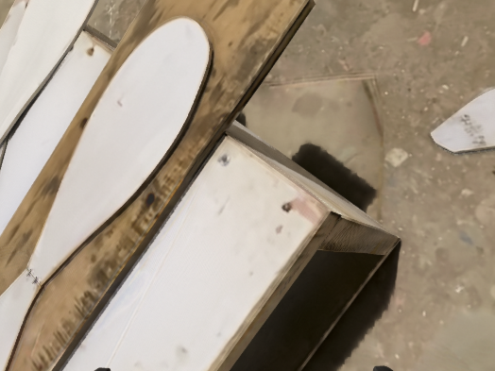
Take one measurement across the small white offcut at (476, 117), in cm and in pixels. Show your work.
Real size ≈ 5.6 cm
Edges: (474, 100), (481, 149)
Size in pixels = √((481 - 474)² + (149 - 100)²) = 49 px
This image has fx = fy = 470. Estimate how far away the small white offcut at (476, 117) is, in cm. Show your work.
Depth = focal length · real size / size in pixels = 470 · 5.6 / 49 = 53.7 cm
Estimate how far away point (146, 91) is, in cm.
29.2
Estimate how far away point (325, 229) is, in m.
0.261
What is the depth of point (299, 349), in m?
0.536
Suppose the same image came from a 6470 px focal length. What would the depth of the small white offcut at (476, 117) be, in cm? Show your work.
Depth = focal length · real size / size in pixels = 6470 · 5.6 / 49 = 739.4 cm
